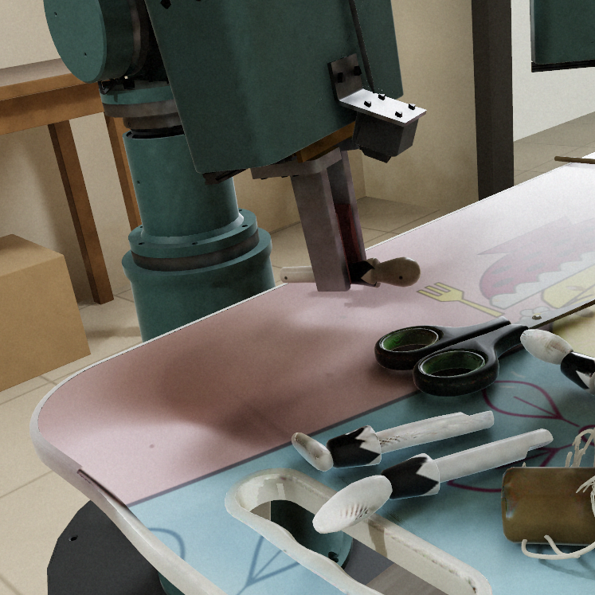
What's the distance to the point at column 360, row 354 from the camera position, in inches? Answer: ~14.9 inches
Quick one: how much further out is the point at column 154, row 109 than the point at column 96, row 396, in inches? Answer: ~14.7 inches
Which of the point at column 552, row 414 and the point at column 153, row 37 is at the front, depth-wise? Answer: The point at column 552, row 414
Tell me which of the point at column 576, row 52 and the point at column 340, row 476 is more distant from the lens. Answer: The point at column 576, row 52
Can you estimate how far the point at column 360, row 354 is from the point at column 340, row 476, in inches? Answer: ~3.8 inches
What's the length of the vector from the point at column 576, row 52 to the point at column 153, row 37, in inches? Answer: ~18.2 inches
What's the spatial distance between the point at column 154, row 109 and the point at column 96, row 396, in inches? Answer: ~17.0 inches
